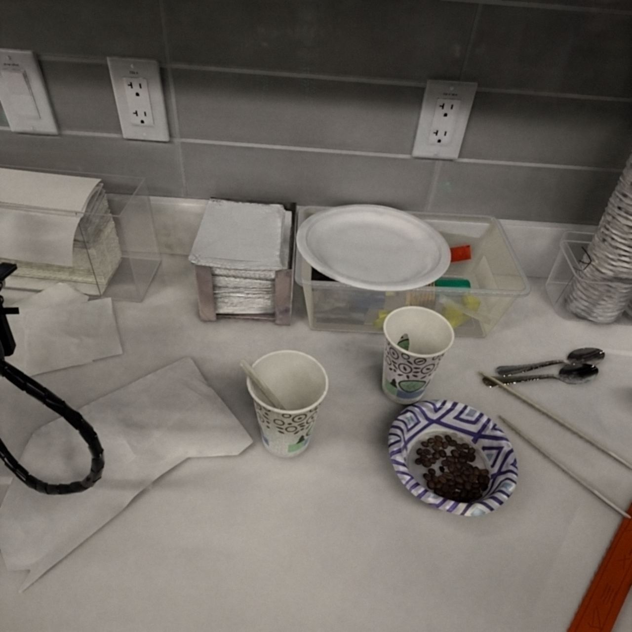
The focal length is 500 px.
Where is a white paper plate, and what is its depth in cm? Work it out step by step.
Pixel: (398, 248)
Edge pixels: (296, 234), (450, 260)
Size in pixels = √((450 − 296)² + (260 − 234)²) = 156 px
Actual size ≈ 22.5 cm
Depth = focal length × actual size ÷ size in pixels = 500 × 22.5 ÷ 156 = 72.1 cm
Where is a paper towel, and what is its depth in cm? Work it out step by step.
Pixel: (17, 237)
Edge pixels: (35, 262), (41, 209)
Size in pixels = √((41 − 35)² + (262 − 209)²) = 53 px
Actual size ≈ 7.5 cm
Depth = focal length × actual size ÷ size in pixels = 500 × 7.5 ÷ 53 = 70.8 cm
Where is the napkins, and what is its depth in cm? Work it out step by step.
Pixel: (247, 247)
Edge pixels: (198, 231), (283, 239)
Size in pixels = √((283 − 198)² + (239 − 231)²) = 85 px
Actual size ≈ 12.1 cm
Depth = focal length × actual size ÷ size in pixels = 500 × 12.1 ÷ 85 = 71.2 cm
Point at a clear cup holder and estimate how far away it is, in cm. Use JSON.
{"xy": [575, 285], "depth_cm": 77.5}
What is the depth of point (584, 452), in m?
0.637
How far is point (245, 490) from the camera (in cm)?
57.2
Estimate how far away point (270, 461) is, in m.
0.599
